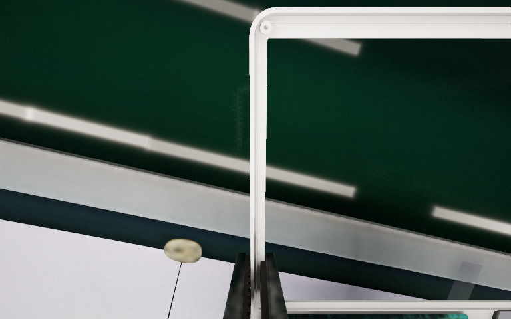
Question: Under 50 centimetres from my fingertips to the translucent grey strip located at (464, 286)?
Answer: Yes

